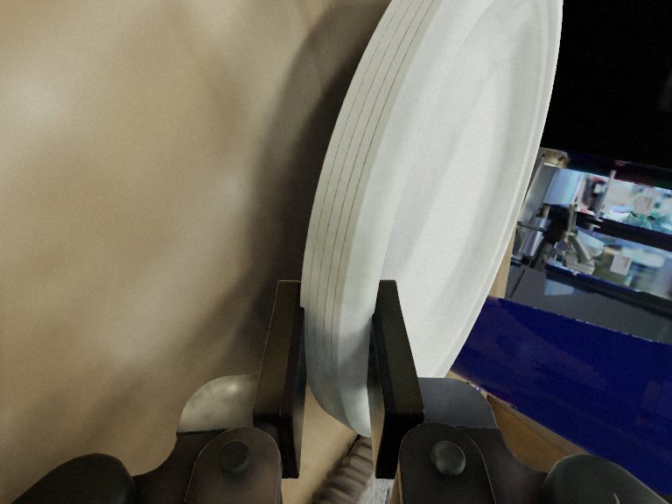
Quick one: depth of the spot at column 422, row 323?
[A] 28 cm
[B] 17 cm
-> [B]
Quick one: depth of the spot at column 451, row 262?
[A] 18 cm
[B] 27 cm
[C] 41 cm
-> [A]
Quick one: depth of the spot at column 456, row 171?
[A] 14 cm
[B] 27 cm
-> [A]
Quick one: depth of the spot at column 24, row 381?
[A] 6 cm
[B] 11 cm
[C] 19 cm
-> [A]
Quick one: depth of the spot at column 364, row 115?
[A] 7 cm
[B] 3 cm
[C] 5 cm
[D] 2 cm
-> [A]
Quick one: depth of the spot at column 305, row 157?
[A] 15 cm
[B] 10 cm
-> [B]
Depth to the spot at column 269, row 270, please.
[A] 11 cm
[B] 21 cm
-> [A]
